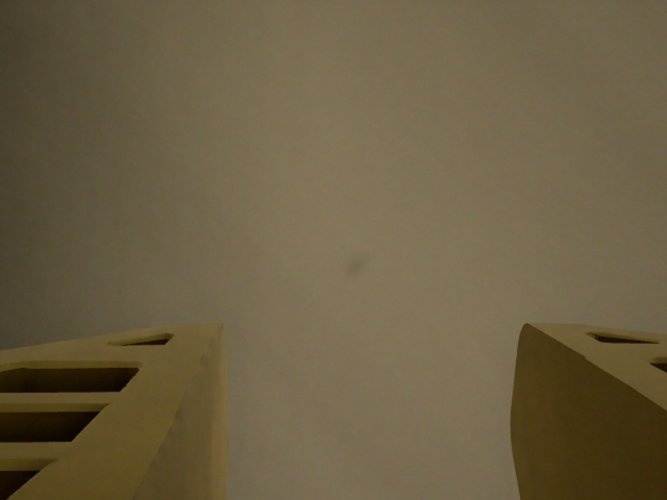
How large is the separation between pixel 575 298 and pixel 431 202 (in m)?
0.032

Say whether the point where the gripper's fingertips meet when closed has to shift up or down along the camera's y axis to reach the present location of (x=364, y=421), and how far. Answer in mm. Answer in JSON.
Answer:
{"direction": "down", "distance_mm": 19}

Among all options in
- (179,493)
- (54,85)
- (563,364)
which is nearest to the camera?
(179,493)

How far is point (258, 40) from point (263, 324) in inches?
1.95

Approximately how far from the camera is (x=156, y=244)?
149 millimetres

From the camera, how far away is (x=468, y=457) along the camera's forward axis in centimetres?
15.8

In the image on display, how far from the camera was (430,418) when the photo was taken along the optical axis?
0.156 meters

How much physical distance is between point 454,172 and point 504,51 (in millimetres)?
23

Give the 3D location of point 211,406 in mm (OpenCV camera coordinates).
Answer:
(-10, 13, 71)

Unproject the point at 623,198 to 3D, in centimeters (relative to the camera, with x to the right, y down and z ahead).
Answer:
(5.2, -0.9, 15.5)

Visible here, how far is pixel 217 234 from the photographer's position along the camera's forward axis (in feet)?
0.491

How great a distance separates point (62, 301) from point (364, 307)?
5.3cm

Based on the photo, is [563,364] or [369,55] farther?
[369,55]

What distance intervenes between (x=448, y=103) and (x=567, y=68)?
0.072ft

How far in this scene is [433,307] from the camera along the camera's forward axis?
15.4cm

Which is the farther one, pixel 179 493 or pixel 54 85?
pixel 54 85

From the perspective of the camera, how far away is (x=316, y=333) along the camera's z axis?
15.3 centimetres

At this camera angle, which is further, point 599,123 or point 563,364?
point 599,123

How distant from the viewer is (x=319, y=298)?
0.152 metres

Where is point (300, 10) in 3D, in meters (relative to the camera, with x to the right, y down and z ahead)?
(-0.006, -0.041, 0.147)

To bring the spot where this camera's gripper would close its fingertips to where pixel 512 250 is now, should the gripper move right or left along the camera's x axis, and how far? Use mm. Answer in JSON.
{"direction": "right", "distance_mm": 28}

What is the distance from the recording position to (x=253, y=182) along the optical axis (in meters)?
0.149

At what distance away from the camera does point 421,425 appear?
0.156m

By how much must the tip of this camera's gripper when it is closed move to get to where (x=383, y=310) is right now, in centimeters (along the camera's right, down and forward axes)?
(0.5, -0.1, 6.6)

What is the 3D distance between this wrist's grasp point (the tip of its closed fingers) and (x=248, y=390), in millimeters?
70

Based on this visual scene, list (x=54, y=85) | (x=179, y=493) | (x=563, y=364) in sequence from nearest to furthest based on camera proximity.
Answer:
(x=179, y=493) → (x=563, y=364) → (x=54, y=85)

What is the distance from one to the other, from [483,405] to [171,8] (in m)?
0.089
